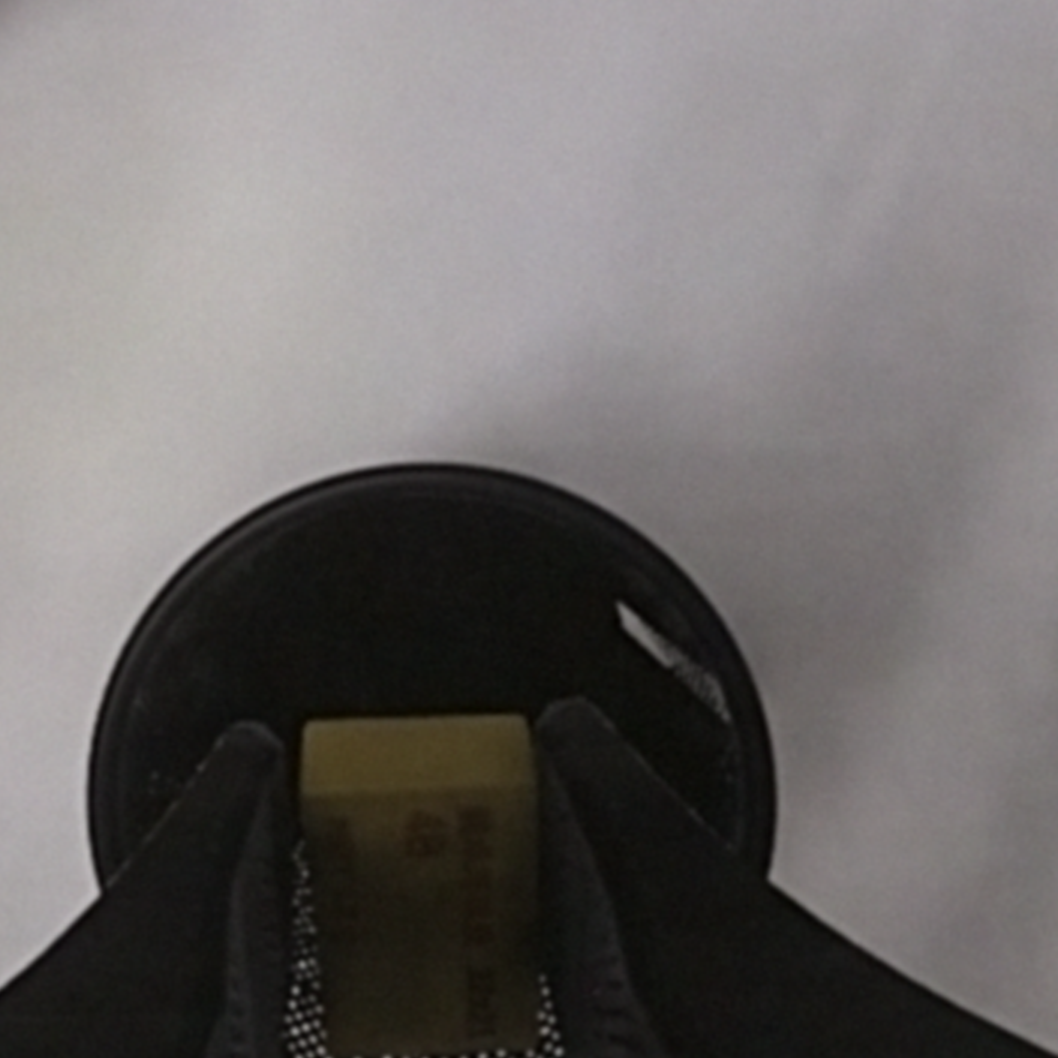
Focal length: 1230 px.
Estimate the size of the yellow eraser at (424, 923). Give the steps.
Physical size ~ 3.4 cm
Endpoints: (418, 718), (428, 1054)
Size in pixels = sqrt((428 - 418)**2 + (1054 - 718)**2) = 336 px
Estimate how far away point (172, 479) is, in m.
0.248
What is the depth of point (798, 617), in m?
0.247
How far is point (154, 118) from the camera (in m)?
0.241
